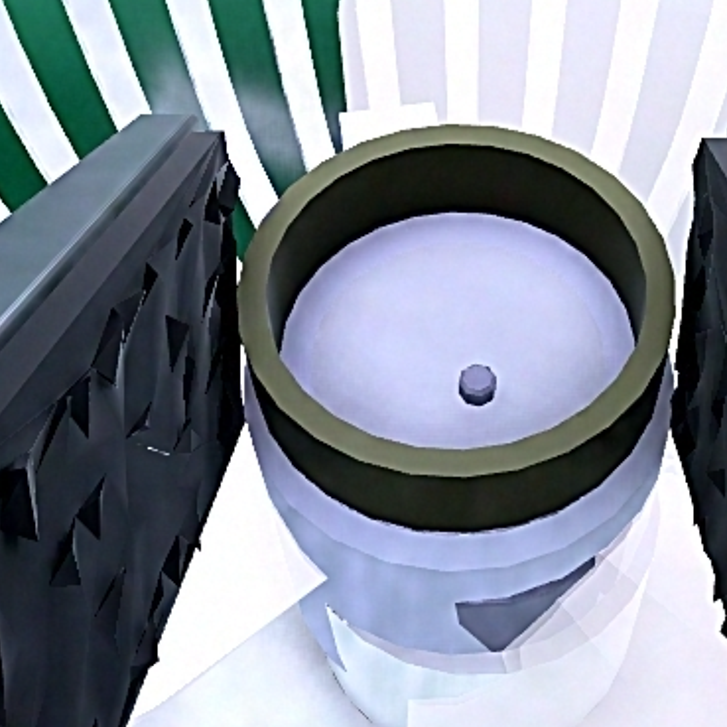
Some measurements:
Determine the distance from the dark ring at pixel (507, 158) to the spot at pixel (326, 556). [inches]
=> I get 1.2 in.
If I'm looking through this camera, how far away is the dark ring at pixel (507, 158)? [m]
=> Maybe 0.093 m.
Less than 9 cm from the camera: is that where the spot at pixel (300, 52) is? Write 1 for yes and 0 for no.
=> 0
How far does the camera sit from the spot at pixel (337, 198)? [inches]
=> 3.7 in, roughly.
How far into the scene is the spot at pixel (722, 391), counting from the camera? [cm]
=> It's about 7.3 cm away.
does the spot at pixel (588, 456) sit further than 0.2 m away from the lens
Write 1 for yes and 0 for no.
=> 0
